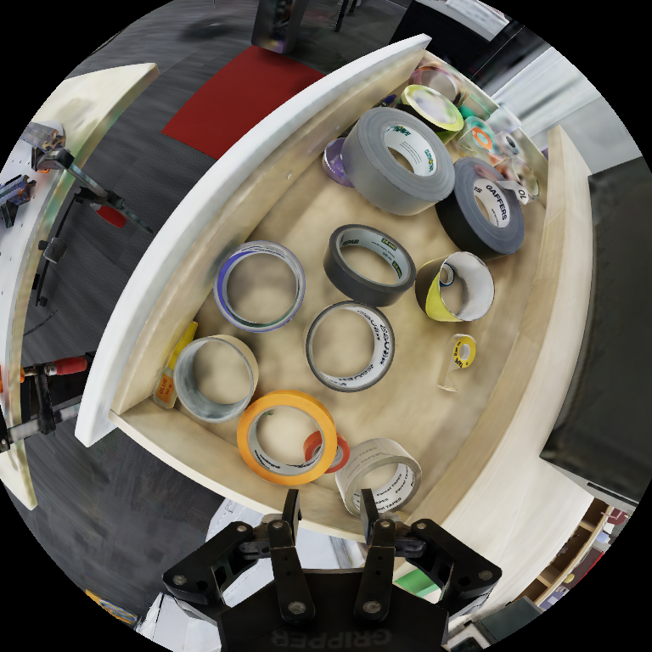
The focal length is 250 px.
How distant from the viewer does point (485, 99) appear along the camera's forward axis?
0.248 metres

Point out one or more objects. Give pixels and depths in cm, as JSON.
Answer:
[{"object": "dark tape roll", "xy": [484, 233], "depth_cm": 26.1}, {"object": "black tape roll", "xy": [385, 357], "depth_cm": 24.3}, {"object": "large grey tape roll", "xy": [389, 189], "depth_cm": 22.7}, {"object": "orange tape", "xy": [255, 452], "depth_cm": 23.6}]

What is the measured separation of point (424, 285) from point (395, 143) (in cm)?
19.8

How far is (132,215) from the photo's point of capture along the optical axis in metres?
0.259

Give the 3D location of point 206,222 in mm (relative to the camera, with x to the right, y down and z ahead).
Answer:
(-95, -83, 169)

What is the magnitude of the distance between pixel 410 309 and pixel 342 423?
160 millimetres

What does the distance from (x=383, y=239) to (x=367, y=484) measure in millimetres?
313

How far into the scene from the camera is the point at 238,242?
0.777 ft

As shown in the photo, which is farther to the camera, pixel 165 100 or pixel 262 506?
pixel 165 100

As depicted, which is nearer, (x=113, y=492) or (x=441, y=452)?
(x=441, y=452)

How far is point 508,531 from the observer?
0.163 meters

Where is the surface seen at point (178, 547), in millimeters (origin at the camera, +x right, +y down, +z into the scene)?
(-880, 1322, 867)

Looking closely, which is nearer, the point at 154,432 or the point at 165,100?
the point at 154,432

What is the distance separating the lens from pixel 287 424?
26.7cm

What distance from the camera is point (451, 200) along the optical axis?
263 millimetres

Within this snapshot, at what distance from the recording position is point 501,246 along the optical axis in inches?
10.53

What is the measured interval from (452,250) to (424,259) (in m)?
0.054

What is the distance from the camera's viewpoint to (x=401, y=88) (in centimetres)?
29.2
